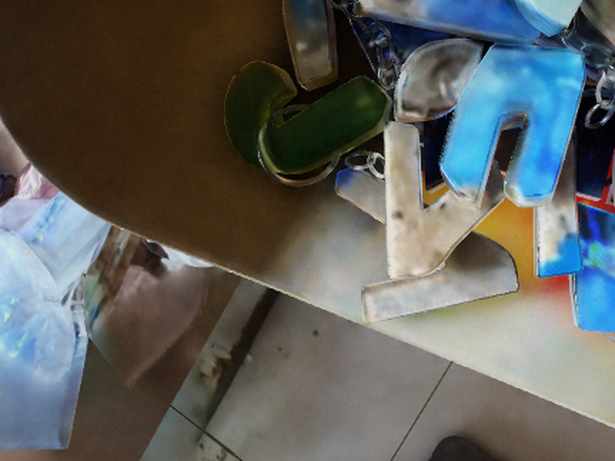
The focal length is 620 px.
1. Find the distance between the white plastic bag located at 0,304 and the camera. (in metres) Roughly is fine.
about 0.76 m
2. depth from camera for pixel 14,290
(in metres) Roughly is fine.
about 0.76 m
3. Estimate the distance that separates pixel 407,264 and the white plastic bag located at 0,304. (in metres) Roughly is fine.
about 0.74 m
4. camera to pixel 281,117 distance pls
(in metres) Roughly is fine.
about 0.17 m
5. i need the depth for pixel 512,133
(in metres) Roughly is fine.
about 0.15 m
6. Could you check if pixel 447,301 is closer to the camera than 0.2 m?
yep
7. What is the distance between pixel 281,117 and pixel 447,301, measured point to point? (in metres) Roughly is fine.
about 0.07 m
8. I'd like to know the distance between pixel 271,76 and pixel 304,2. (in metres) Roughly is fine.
about 0.02 m
